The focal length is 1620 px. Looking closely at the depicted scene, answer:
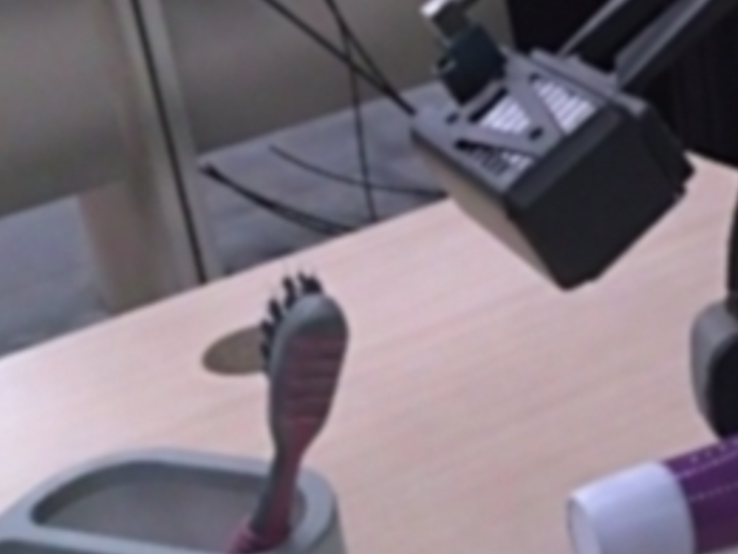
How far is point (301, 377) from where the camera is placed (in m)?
0.293

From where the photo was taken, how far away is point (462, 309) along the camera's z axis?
0.682m

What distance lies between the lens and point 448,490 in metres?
0.550

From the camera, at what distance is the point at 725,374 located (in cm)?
42.5

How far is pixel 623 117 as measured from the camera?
318 mm

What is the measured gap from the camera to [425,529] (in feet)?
1.740
